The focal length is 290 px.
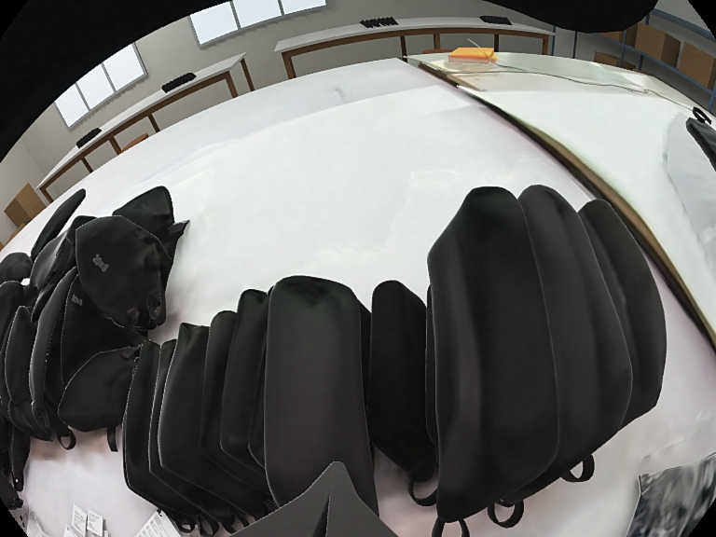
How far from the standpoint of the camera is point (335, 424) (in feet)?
0.346

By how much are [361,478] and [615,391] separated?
0.119 m

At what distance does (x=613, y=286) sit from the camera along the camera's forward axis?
0.404 ft

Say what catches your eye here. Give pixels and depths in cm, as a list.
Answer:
- black pouch (245, 335): 21.8 cm

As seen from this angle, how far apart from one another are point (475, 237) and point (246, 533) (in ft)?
0.499

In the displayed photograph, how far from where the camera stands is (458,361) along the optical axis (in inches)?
5.55

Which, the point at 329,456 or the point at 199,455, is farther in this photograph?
the point at 199,455

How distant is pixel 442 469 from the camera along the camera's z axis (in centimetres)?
12.9

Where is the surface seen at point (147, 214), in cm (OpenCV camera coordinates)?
(-35.7, -9.1, 40.3)

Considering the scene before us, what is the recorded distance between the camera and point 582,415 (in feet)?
0.295

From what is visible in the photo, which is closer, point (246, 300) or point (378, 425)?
point (378, 425)

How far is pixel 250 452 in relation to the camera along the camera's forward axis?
16.9cm

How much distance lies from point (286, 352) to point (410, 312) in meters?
0.131

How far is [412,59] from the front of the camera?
99.8cm

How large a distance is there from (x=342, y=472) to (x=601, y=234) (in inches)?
7.20

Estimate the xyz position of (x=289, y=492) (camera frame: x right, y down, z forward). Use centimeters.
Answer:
(-2.8, 9.0, 9.2)

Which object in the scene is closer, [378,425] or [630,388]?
[630,388]

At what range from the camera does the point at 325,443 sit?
10.1 centimetres
